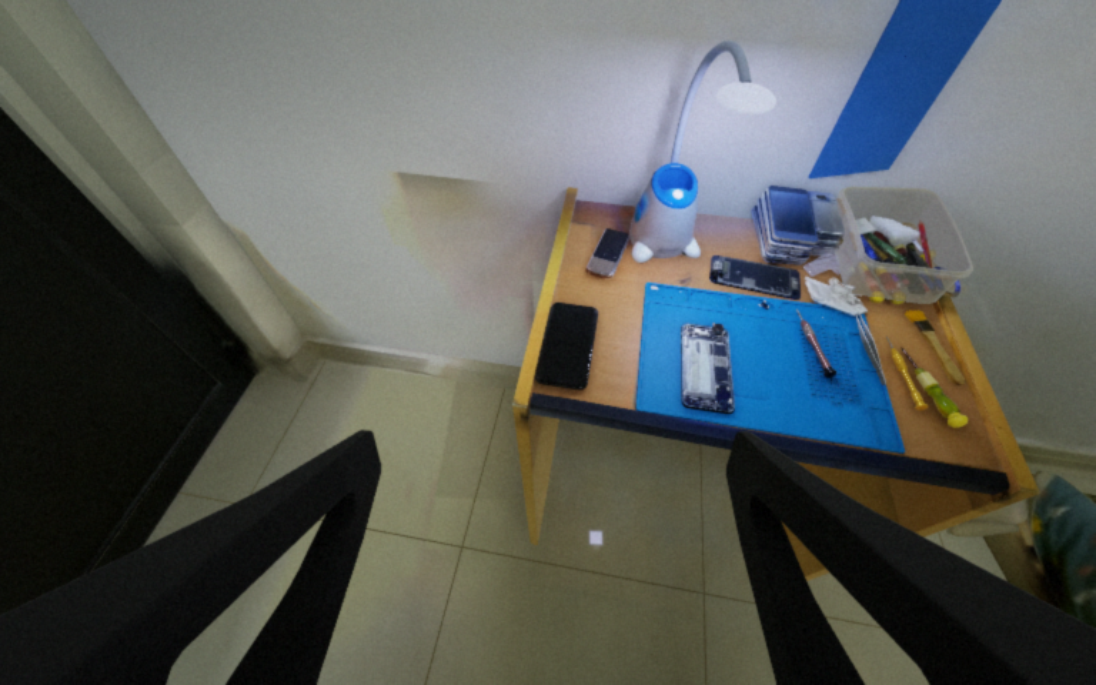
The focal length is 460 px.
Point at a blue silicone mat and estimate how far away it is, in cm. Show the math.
Position in the image: (855, 406)
Endpoints: (640, 343), (880, 382)
Span in the image = √((880 - 640)² + (382 - 343)²) = 243 px
Physical span ≈ 31.7 cm
Depth = focal length × physical span / span in the image = 460 × 31.7 / 243 = 60.0 cm
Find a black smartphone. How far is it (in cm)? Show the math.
Position in the image: (564, 343)
Endpoints: (544, 342), (593, 349)
Span in the image = √((593 - 544)² + (349 - 342)²) = 49 px
Physical span ≈ 6.9 cm
Depth = focal length × physical span / span in the image = 460 × 6.9 / 49 = 64.8 cm
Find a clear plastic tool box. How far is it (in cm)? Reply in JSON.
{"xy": [898, 199], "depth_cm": 74.7}
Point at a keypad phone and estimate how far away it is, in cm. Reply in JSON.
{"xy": [601, 266], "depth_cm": 72.1}
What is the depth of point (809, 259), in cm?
74.8
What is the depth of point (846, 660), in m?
0.084
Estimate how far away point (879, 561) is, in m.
0.063
